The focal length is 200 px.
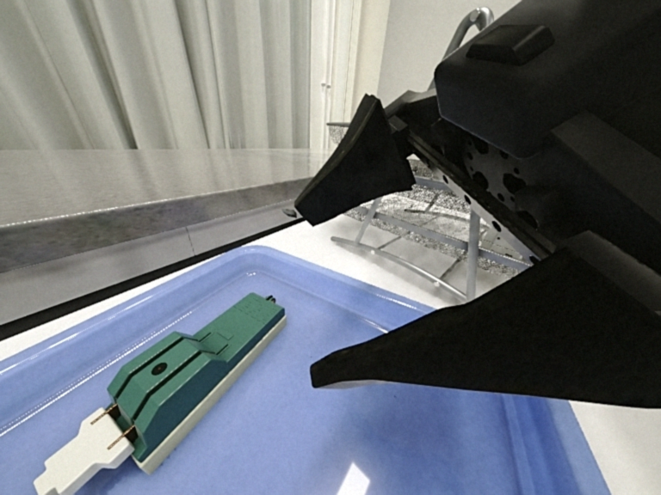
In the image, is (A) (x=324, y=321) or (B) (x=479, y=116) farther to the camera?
(A) (x=324, y=321)

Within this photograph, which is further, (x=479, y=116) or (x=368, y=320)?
(x=368, y=320)

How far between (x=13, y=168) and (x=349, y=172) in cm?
54.7

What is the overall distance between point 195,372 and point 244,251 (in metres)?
0.162

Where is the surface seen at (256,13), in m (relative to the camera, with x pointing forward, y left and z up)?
(0.750, 0.280, 0.883)

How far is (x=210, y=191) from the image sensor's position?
0.269 meters

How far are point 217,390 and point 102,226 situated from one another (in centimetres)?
19.7

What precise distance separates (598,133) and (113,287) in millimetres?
389

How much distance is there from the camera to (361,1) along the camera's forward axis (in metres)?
1.165

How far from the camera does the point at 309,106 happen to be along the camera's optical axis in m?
1.084

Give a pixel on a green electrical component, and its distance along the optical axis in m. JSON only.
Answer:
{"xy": [146, 406], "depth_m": 0.105}

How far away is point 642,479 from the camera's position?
124 mm

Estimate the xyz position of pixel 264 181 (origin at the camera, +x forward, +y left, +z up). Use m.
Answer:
(0.339, 0.112, 0.112)

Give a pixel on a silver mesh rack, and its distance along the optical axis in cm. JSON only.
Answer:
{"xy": [468, 247], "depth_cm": 21.3}

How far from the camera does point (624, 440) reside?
5.52 inches

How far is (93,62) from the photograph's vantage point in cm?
51.2

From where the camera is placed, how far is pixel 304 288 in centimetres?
24.2

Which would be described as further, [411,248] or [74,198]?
[411,248]

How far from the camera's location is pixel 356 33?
1.219 m
